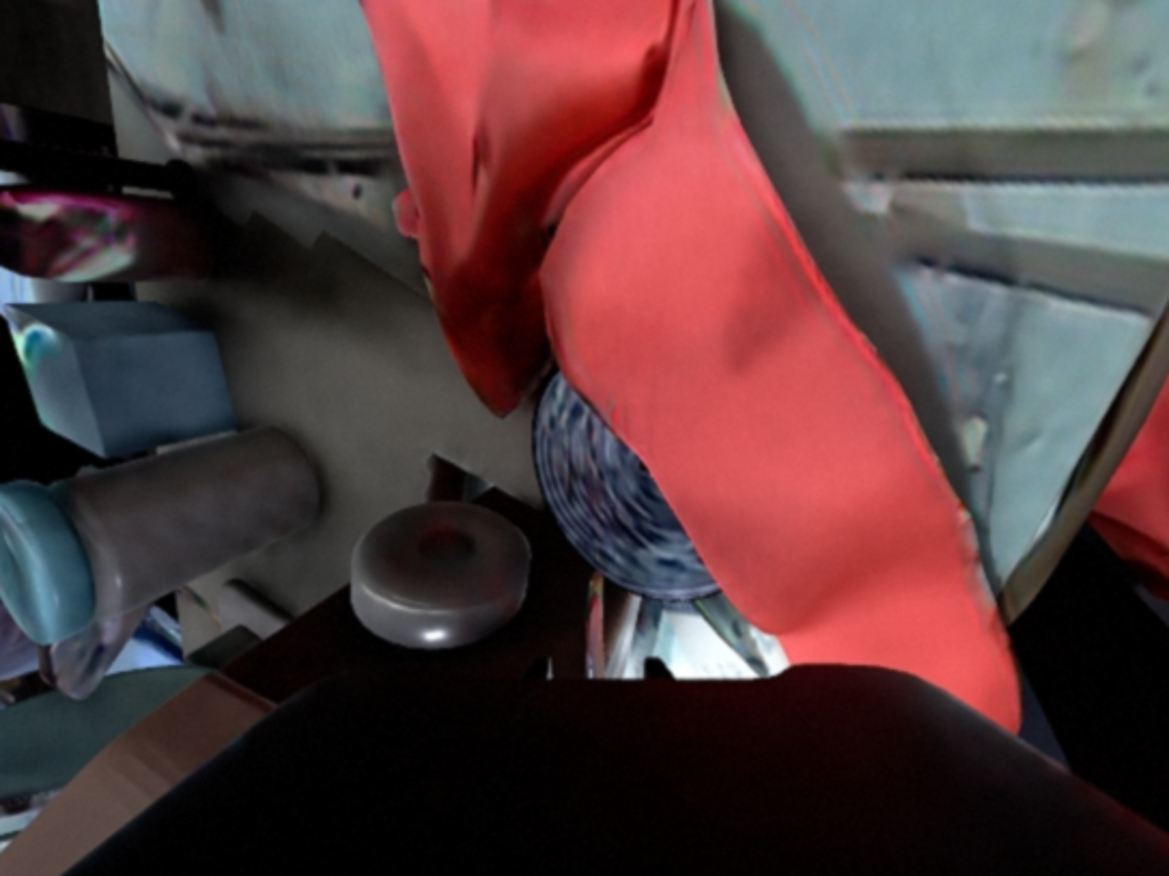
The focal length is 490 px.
<question>Is the breadth of the thick grey disc at pixel (414, 584) smaller than 6 inches? Yes or no?</question>
<answer>yes</answer>
<question>Tell me how far into the scene the jar at pixel (87, 534) sits, measured from the camera. Roughly is fine. Spell it out.</question>
<answer>eight inches</answer>
<question>The thick grey disc at pixel (414, 584) vs the blue-grey carton at pixel (153, 382), which is nearer the lens?</question>
<answer>the thick grey disc</answer>
